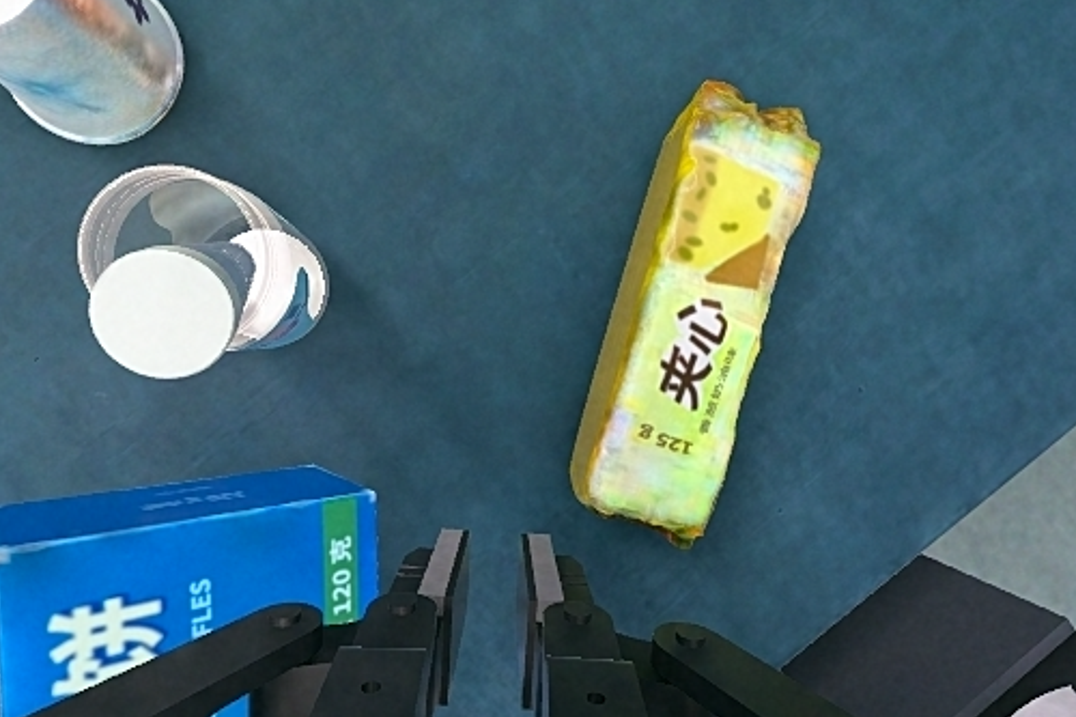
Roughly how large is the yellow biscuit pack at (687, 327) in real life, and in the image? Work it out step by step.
Actual size ~ 19.1 cm
Endpoints: (630, 520), (755, 103)
Size in pixels = sqrt((755 - 630)**2 + (520 - 103)**2) = 435 px
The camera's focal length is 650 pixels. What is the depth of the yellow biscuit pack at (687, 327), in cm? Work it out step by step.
Depth = focal length * actual size / size in pixels = 650 * 19.1 / 435 = 28.5 cm
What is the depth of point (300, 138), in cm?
29.9
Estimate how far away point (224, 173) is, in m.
0.296
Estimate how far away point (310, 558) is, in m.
0.193
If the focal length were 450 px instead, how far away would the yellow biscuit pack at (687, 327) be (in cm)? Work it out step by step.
Depth = focal length * actual size / size in pixels = 450 * 19.1 / 435 = 19.8 cm
